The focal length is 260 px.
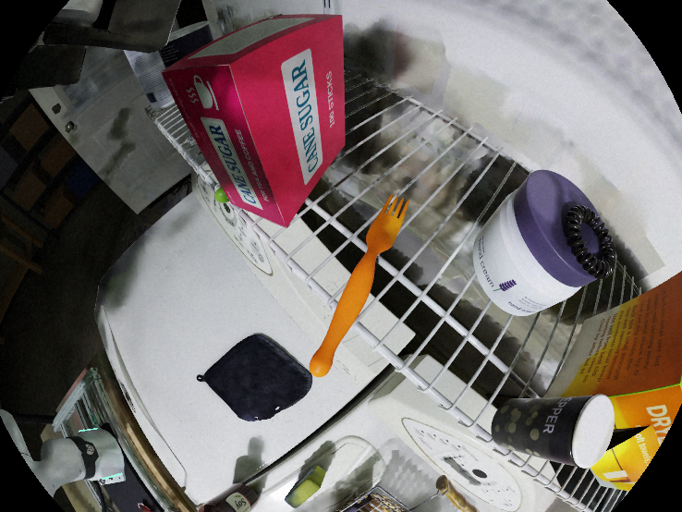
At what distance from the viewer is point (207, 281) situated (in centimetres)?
53.1

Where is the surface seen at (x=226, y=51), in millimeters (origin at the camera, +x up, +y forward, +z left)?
(112, 99, 62)

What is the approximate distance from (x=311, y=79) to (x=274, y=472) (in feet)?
1.921

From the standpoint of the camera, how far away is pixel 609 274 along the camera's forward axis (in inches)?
3.86

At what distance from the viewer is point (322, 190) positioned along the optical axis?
85.2 centimetres

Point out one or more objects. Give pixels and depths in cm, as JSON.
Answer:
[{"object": "dark navy pot holder", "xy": [274, 375], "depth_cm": 43.9}, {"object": "green-grey sponge", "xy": [299, 494], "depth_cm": 27.8}, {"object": "pink box", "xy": [267, 98], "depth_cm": 12.5}, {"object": "white jar", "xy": [527, 284], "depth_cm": 14.2}, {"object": "basket", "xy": [447, 490], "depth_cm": 24.2}]

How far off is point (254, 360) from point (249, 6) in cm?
80.8

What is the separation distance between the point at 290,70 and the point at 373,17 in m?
0.299

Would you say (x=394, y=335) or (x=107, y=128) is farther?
(x=107, y=128)

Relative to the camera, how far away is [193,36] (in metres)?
0.214

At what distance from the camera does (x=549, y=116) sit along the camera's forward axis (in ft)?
0.692

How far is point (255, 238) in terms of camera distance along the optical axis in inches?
17.96

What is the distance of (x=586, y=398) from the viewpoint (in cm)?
7.6

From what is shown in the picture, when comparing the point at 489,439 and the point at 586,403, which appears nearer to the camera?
the point at 586,403

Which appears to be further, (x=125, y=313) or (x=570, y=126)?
(x=125, y=313)

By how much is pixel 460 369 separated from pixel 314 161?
4.063ft

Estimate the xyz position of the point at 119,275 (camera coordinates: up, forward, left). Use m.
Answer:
(-0.054, 0.534, 0.624)

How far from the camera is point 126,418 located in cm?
44.4
